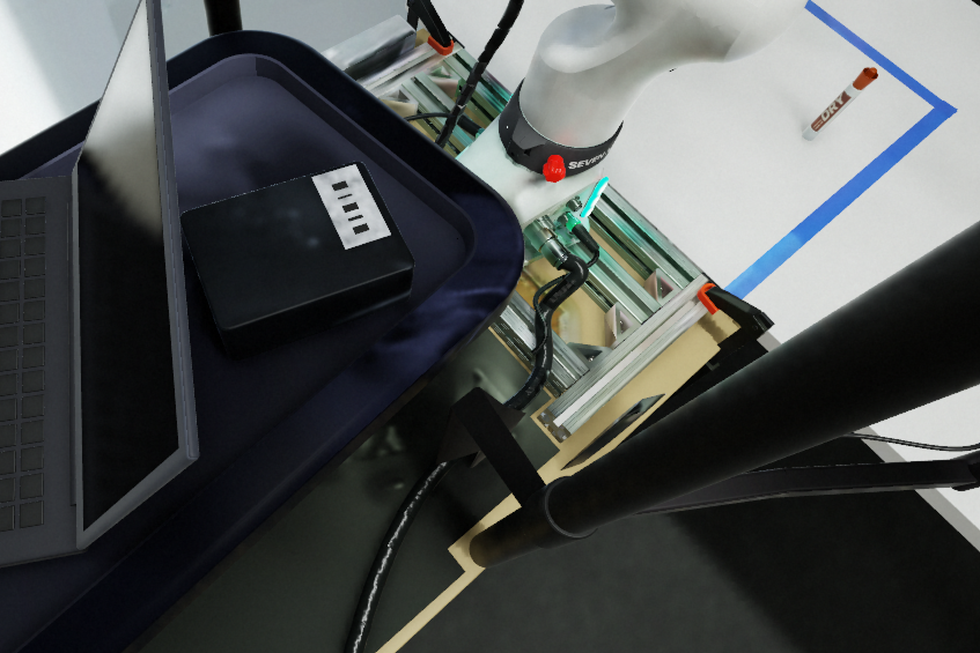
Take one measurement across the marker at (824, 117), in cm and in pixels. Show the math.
Real span ≈ 9.0 cm
Opposite edges: (804, 138), (854, 88)
Span in pixels = √((854 − 804)² + (138 − 88)²) = 71 px
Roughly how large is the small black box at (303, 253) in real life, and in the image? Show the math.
Real span ≈ 15.4 cm
Opposite edges: (203, 289), (395, 221)
Span in pixels = √((395 − 203)² + (289 − 221)²) = 204 px
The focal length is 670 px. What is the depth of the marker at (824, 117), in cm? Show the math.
Distance = focal length × real span / span in pixels = 670 × 9.0 / 71 = 84.9 cm
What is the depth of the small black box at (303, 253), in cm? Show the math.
Distance = focal length × real span / span in pixels = 670 × 15.4 / 204 = 50.6 cm
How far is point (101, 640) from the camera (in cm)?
41.1
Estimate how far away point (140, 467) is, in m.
0.343
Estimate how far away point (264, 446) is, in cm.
47.1
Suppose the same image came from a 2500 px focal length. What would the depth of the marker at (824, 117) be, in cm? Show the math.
Distance = focal length × real span / span in pixels = 2500 × 9.0 / 71 = 316.9 cm
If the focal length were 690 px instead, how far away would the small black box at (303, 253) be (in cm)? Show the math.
Distance = focal length × real span / span in pixels = 690 × 15.4 / 204 = 52.1 cm
